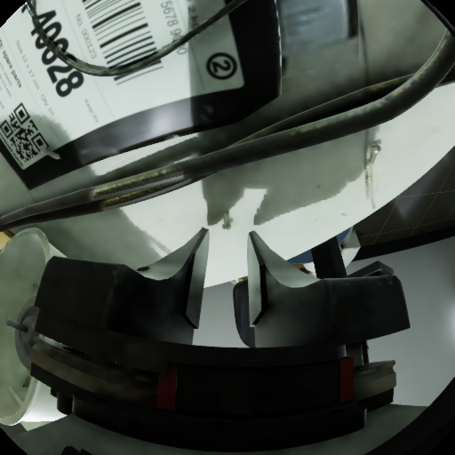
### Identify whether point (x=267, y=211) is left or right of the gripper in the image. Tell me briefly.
Right!

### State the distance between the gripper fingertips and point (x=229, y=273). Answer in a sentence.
It measures 99 millimeters.

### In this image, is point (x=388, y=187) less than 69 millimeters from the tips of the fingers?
No.

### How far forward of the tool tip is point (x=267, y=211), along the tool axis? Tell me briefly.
About 10 millimeters.

